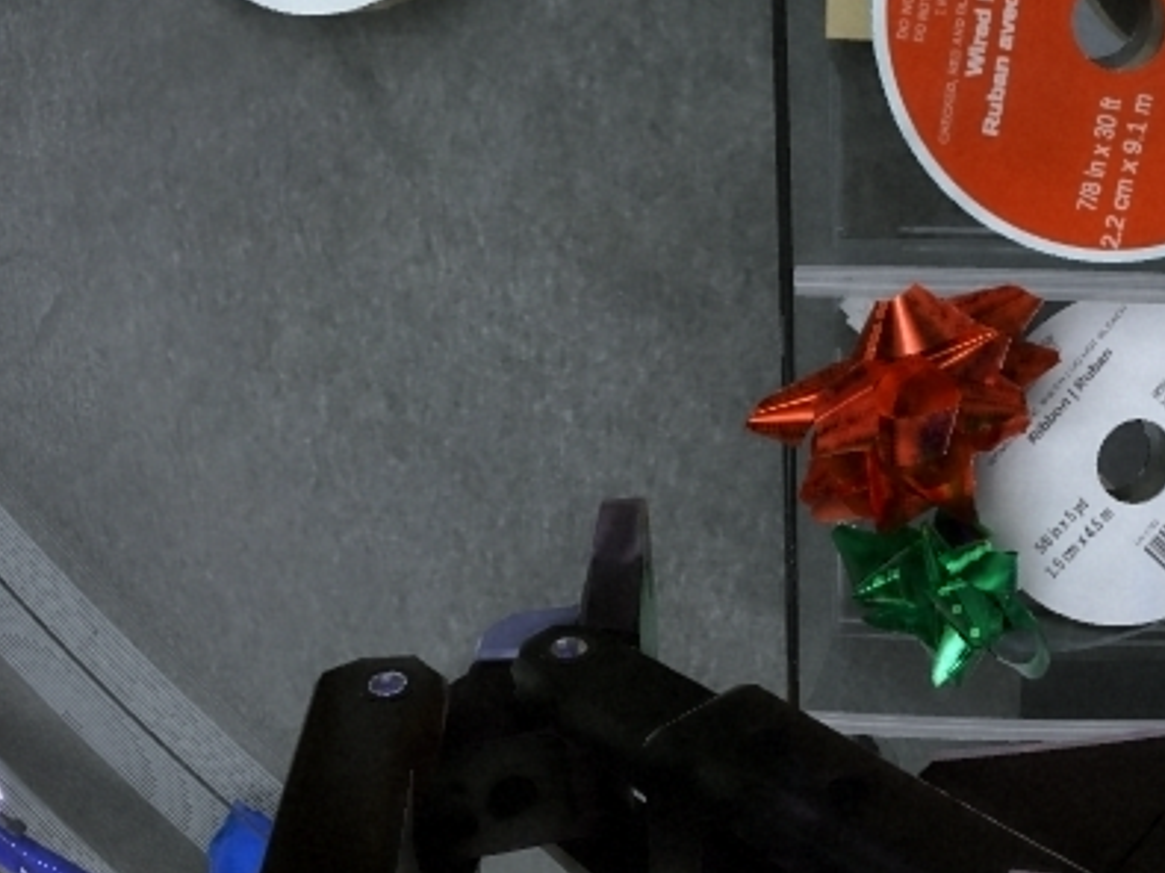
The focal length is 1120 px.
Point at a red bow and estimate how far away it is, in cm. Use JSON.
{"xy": [886, 449], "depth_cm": 22.2}
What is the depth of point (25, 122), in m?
0.31
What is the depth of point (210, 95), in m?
0.30
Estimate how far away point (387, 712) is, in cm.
10.1
